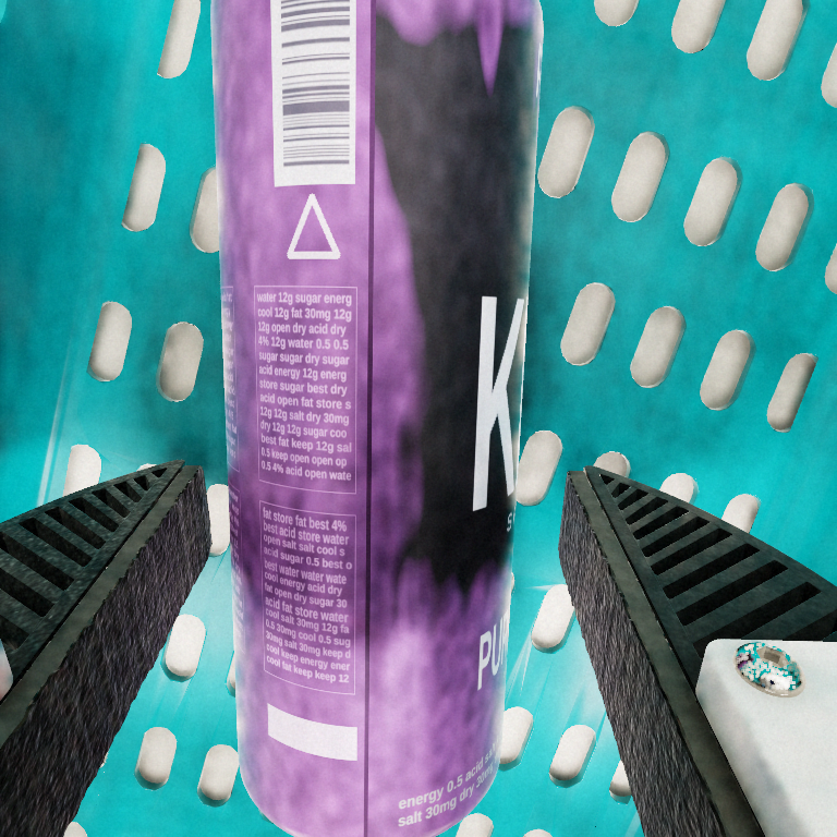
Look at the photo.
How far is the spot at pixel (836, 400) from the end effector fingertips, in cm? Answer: 11.1cm
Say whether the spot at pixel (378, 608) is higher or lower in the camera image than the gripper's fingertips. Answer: lower
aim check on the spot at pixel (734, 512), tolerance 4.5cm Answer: no
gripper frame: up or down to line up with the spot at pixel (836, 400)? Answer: up
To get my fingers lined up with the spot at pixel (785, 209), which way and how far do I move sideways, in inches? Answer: right: 3.7in
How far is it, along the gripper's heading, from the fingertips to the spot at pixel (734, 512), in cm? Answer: 1.9cm
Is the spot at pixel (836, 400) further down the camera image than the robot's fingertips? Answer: no
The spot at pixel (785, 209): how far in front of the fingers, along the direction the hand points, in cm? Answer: 3.5cm
